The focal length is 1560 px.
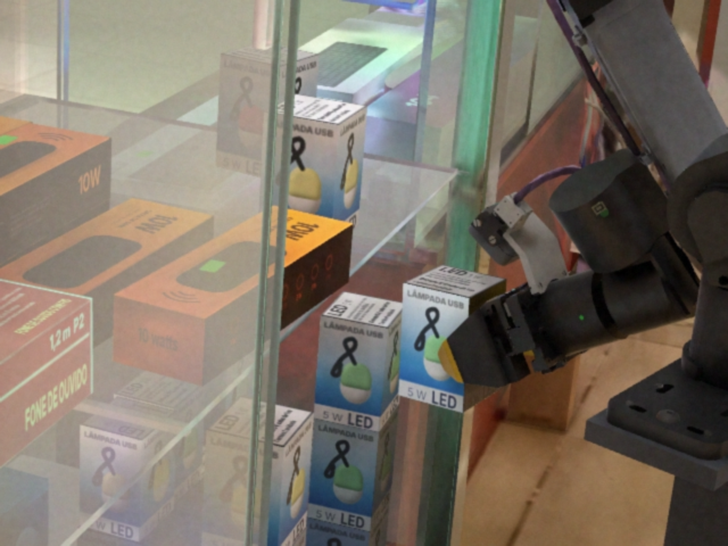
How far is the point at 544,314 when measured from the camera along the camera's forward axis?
1.155 meters

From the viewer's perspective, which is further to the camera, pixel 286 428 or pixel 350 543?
pixel 350 543

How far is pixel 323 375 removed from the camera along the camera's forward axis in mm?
1286

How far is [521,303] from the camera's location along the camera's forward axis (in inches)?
45.10

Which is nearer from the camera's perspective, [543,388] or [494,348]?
[494,348]

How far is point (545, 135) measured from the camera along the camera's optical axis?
1.993 m

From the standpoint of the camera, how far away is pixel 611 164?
3.594ft

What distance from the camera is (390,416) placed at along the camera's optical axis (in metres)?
1.319

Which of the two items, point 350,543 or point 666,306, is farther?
point 350,543

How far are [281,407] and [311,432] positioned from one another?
27mm

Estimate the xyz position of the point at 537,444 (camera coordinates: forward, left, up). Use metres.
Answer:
(1.918, -0.214, -0.211)

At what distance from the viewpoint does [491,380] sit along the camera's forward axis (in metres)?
1.162

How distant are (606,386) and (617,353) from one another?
11.8 centimetres

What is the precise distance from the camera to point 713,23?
2.453 meters

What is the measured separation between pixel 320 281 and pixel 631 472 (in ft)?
3.105

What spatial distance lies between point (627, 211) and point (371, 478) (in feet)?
1.172

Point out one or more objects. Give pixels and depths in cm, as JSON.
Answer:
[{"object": "led bulb box", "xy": [339, 481], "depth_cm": 131.5}]

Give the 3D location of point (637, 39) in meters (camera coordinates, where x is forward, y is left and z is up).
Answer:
(1.034, -0.182, 0.155)
